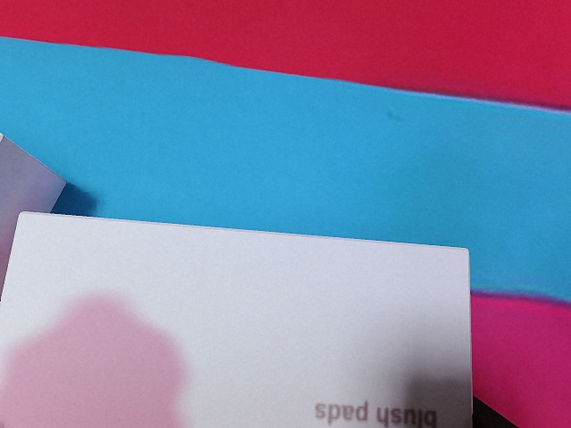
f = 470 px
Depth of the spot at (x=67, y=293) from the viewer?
8.4 cm
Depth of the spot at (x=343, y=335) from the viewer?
8.5 cm
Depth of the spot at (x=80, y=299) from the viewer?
8.4 cm
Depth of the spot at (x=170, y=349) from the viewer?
8.3 cm
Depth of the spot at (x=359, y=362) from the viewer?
8.4 cm
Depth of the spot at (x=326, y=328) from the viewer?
8.5 cm
